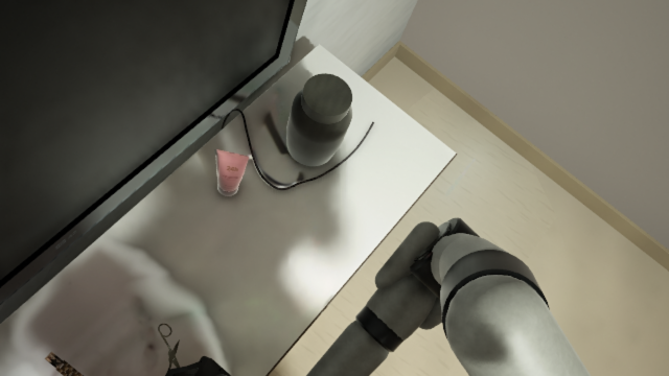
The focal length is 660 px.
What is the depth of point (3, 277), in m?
0.869
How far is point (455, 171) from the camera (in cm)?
214.7
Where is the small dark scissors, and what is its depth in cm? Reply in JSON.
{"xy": [172, 356], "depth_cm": 101.7}
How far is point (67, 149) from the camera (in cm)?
76.0
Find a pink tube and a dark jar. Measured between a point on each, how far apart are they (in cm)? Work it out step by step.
Pink tube: at (232, 164), depth ≈ 106.8 cm
Dark jar: at (326, 100), depth ≈ 106.7 cm
Offset across the image ≈ 18.5 cm
Depth offset = 106.8 − 106.7 = 0.1 cm
Total distance = √(offset across the image² + depth offset²) = √(18.5² + 0.1²) = 18.5 cm
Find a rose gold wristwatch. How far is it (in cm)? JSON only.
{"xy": [53, 357], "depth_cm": 98.5}
